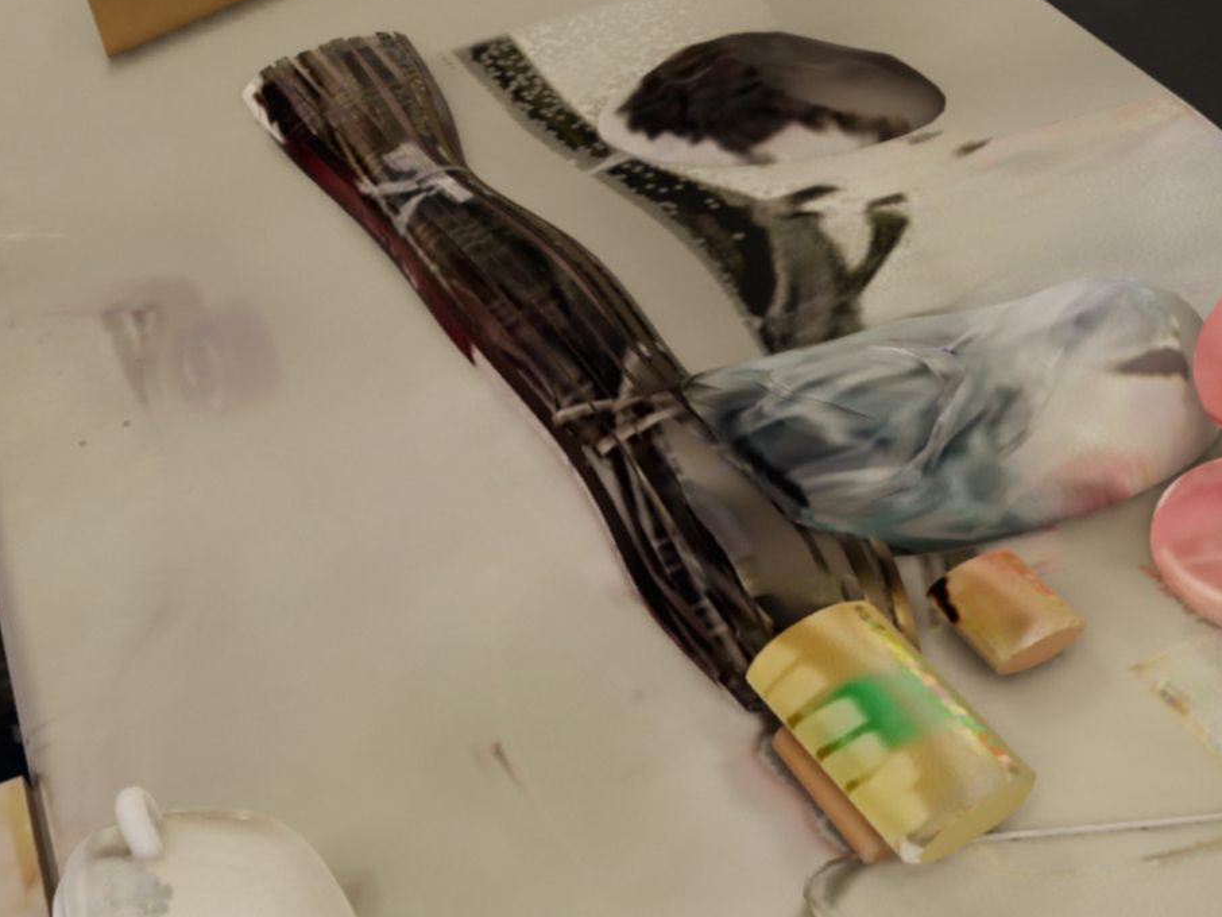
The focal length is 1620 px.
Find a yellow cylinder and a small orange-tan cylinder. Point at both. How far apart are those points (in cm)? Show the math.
Yellow cylinder: at (904, 738), depth: about 107.7 cm
Small orange-tan cylinder: at (1002, 604), depth: about 118.0 cm
Offset in the image plane: about 12.5 cm
Depth offset = 118.0 - 107.7 = 10.3 cm
Total distance = sqrt(offset in the image plane^2 + depth offset^2) = sqrt(12.5^2 + 10.3^2) = 16.2 cm
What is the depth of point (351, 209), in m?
1.64
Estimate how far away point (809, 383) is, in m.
1.30
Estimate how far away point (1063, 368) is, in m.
1.26
